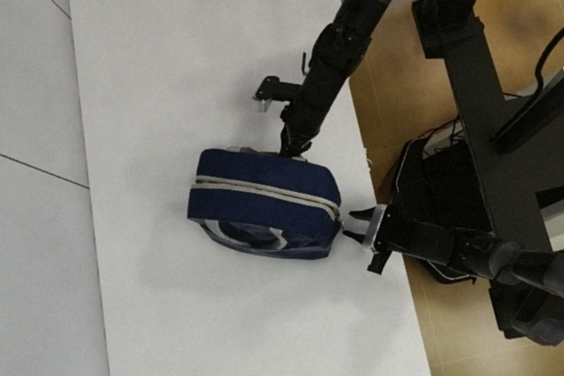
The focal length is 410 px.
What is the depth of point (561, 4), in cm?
169.4
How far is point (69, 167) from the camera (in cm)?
80.9
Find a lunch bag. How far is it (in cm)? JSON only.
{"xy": [241, 219], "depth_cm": 60.6}
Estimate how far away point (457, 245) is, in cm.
59.6
